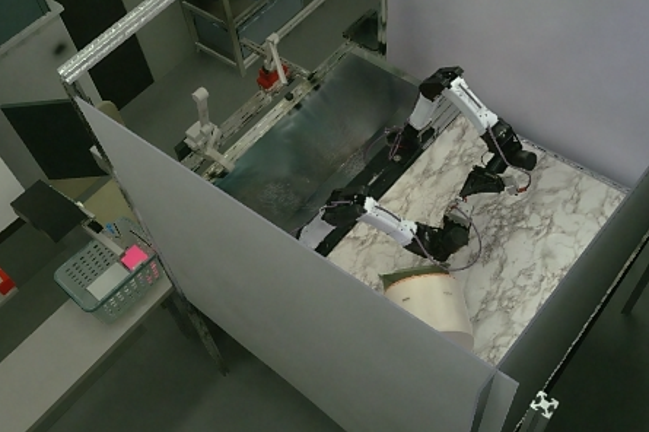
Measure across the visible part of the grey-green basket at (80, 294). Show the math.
Physical size ≈ 24.4 cm
Edges: (88, 243), (138, 300)
Size in pixels = √((138 − 88)² + (300 − 243)²) = 76 px
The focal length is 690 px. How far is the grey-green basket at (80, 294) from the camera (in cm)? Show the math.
Distance from the camera = focal length × physical size ÷ size in pixels = 690 × 24.4 ÷ 76 = 221.5 cm
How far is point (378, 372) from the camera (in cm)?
143.6
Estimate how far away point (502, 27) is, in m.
2.261
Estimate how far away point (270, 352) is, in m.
1.988
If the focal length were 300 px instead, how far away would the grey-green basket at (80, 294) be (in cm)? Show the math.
Distance from the camera = focal length × physical size ÷ size in pixels = 300 × 24.4 ÷ 76 = 96.3 cm
